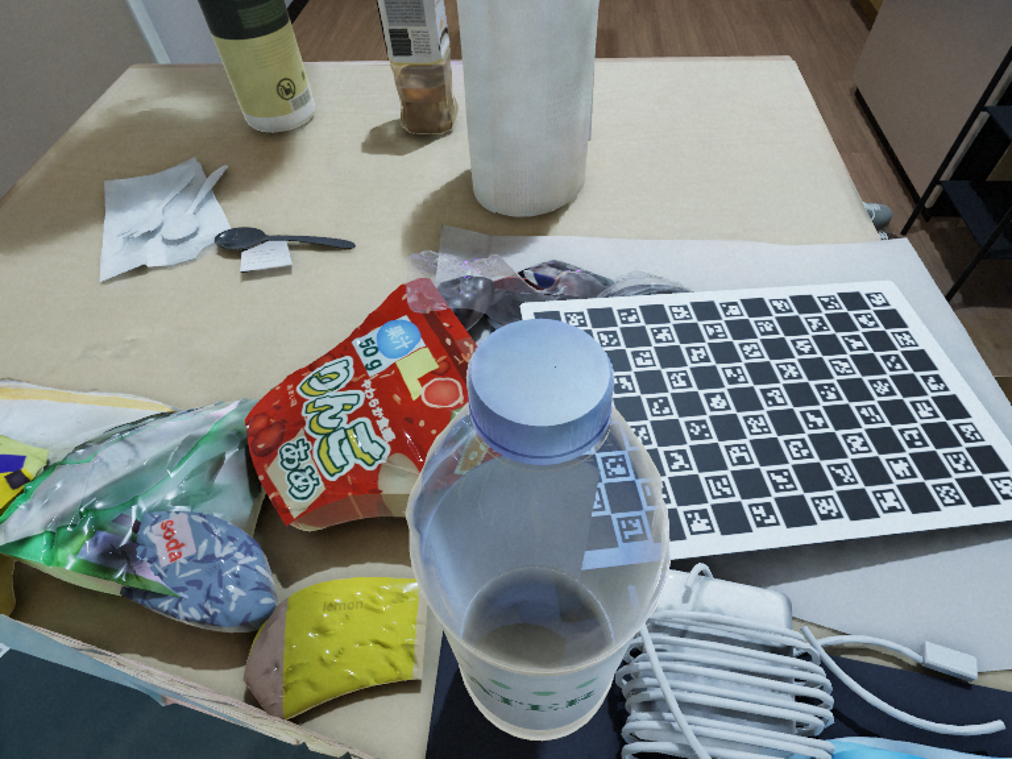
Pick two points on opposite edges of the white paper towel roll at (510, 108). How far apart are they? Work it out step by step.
Real size ≈ 11.5 cm
Endpoints: (465, 108), (592, 108)
Size in pixels = 592 - 465 = 127 px
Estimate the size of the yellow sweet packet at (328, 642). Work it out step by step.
Real size ≈ 10.1 cm
Endpoints: (245, 669), (426, 612)
Size in pixels = sqrt((426 - 245)^2 + (669 - 612)^2) = 190 px
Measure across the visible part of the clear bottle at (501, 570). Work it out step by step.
Real size ≈ 7.2 cm
Endpoints: (412, 569), (667, 574)
Size in pixels = sqrt((667 - 412)^2 + (574 - 569)^2) = 255 px
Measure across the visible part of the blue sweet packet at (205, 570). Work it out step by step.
Real size ≈ 8.0 cm
Endpoints: (137, 552), (275, 590)
Size in pixels = sqrt((275 - 137)^2 + (590 - 552)^2) = 143 px
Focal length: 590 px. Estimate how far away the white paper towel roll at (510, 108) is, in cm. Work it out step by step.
Depth = focal length * real size / size in pixels = 590 * 11.5 / 127 = 53.4 cm
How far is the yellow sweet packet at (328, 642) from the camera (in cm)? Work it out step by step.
Depth = focal length * real size / size in pixels = 590 * 10.1 / 190 = 31.4 cm
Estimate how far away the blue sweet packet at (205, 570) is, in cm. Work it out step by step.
Depth = focal length * real size / size in pixels = 590 * 8.0 / 143 = 33.0 cm
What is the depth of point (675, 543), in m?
0.335
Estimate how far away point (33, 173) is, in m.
0.669
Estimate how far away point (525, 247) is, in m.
0.537
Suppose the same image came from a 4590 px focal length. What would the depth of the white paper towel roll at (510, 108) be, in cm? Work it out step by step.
Depth = focal length * real size / size in pixels = 4590 * 11.5 / 127 = 415.6 cm
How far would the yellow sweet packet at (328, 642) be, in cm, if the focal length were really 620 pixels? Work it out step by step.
Depth = focal length * real size / size in pixels = 620 * 10.1 / 190 = 33.0 cm
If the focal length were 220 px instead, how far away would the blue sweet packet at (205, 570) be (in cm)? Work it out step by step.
Depth = focal length * real size / size in pixels = 220 * 8.0 / 143 = 12.3 cm
